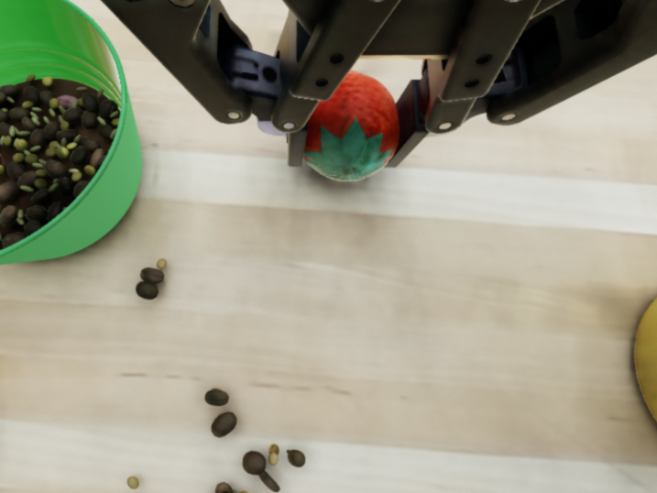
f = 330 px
Q: What's the camera depth reading for the surface at (134, 97)? Say it as you would aloud.
A: one hundred sixty-three millimetres
Q: Distance of the surface at (486, 333) relative to the surface at (208, 298)? Say it as you would aloud.
A: one hundred thirty-one millimetres
Q: How far is the surface at (539, 224) from me, looking through this camera? Say it as you would aloud.
A: one hundred eighty-six millimetres
